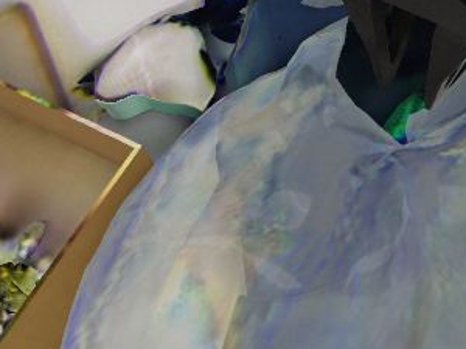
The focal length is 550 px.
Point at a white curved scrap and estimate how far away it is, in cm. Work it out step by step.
Position in the image: (180, 73)
Edge pixels: (96, 69), (214, 65)
Span in the image = √((214 − 96)² + (69 − 65)²) = 118 px
Physical span ≈ 8.2 cm
Depth = focal length × physical span ÷ span in the image = 550 × 8.2 ÷ 118 = 38.2 cm
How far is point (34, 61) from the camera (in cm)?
44.7
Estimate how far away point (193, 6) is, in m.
0.445
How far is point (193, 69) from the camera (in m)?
0.399
